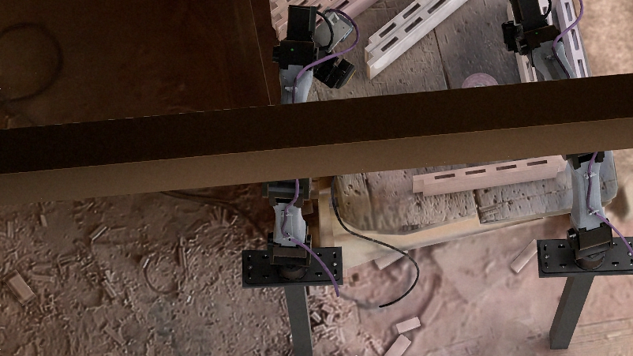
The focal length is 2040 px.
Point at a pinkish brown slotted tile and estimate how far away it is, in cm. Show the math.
Position in the image: (500, 178)
Opposite edges: (412, 187), (566, 164)
Span in the image = sqrt((566 - 412)^2 + (187 - 164)^2) = 156 px
Physical span: about 33.1 cm
Distance from the camera = focal length * physical span / span in the image = 2040 * 33.1 / 156 = 432.8 cm
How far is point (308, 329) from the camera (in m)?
4.675
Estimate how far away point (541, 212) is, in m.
4.321
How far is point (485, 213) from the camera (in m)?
4.319
